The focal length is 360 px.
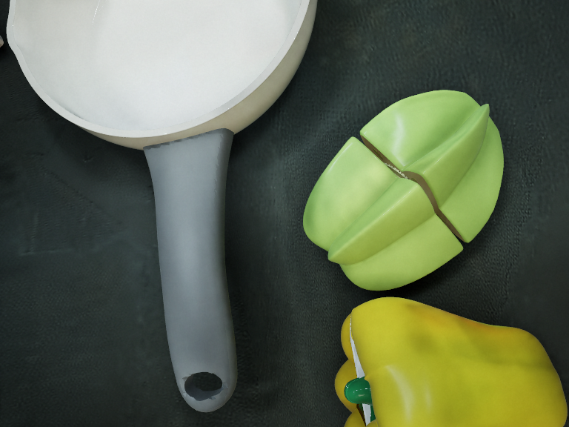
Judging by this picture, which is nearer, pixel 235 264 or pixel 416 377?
pixel 416 377

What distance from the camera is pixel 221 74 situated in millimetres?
156

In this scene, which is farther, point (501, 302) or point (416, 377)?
point (501, 302)

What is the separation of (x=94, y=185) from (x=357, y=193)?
120 millimetres

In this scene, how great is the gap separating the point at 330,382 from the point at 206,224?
0.247 feet

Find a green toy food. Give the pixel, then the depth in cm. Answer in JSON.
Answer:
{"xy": [357, 233], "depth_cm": 10.2}

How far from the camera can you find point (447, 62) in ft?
0.471

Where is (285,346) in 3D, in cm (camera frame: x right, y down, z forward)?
(0.0, 5.1, 14.1)

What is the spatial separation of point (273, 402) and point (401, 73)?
138mm

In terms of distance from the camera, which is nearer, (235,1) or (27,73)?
(27,73)

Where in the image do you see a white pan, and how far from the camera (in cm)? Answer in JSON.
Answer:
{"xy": [152, 73], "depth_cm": 16.2}

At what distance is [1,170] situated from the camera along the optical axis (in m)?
0.173

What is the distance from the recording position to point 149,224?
0.157 m

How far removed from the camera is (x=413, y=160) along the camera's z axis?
11.2 cm

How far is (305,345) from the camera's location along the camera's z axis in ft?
0.457

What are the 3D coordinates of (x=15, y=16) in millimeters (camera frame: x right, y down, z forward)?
(-104, -76, 141)

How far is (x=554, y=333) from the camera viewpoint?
126mm

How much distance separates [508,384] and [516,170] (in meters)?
0.077

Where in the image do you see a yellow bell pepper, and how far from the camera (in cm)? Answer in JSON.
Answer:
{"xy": [347, 373], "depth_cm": 12.0}

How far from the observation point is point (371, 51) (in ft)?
0.490
